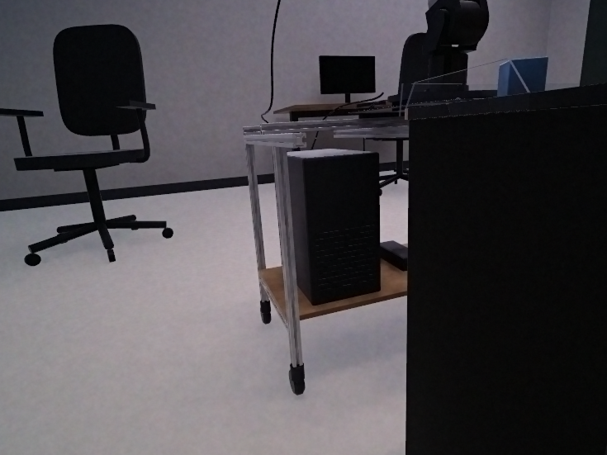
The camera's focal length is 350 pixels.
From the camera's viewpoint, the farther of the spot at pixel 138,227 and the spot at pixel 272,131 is the spot at pixel 138,227.
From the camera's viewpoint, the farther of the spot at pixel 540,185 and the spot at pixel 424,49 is the spot at pixel 424,49.
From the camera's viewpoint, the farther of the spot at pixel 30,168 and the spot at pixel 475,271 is the spot at pixel 30,168.
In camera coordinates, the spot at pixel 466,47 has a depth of 57.6 cm.
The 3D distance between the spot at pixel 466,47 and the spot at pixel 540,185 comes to 43.1 cm.
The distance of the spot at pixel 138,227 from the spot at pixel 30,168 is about 51.8 cm.
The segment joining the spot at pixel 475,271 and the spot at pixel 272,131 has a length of 46.1 cm.
